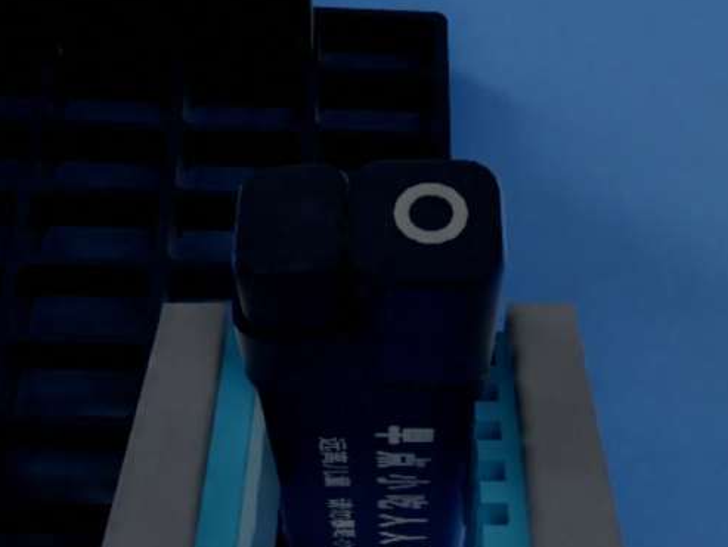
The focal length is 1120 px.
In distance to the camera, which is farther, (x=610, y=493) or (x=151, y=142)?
(x=151, y=142)

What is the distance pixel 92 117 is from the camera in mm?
189

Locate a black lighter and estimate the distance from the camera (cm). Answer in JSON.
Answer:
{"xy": [384, 371], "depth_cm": 8.7}

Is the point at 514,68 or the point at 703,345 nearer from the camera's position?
the point at 703,345

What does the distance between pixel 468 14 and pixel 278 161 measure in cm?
5.0

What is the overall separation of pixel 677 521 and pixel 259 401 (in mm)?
92

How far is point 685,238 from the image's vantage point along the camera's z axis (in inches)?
7.31

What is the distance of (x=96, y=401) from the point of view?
16.5 centimetres

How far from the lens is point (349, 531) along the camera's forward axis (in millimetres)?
120

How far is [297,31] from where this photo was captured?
17.8cm

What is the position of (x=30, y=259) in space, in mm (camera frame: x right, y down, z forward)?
(-49, -2, 165)

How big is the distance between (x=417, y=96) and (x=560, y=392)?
10.7cm

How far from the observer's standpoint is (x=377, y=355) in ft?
0.279

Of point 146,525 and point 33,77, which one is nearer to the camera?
point 146,525

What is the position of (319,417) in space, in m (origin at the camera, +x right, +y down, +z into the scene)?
(-0.004, 0.012, 0.095)

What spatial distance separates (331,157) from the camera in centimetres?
18.3

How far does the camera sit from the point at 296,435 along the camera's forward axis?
0.098 meters
